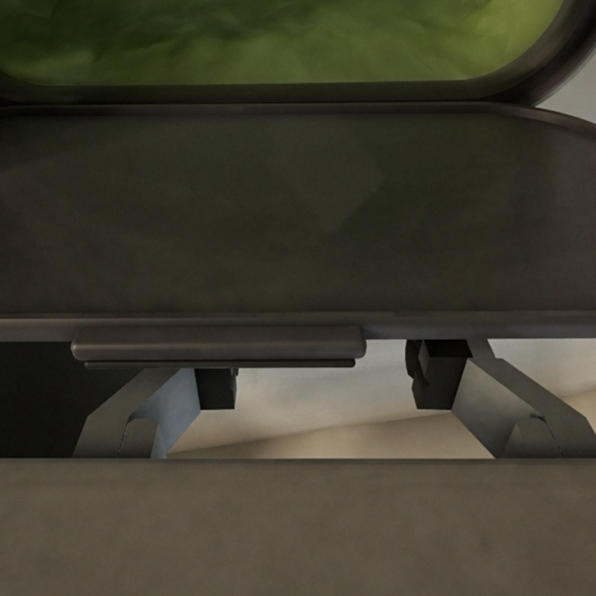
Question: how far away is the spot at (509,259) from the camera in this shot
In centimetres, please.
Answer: 11.5

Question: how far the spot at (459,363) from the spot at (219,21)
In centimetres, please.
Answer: 22.3

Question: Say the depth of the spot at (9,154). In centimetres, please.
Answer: 15.9

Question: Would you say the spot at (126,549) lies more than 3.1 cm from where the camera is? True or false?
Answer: True.

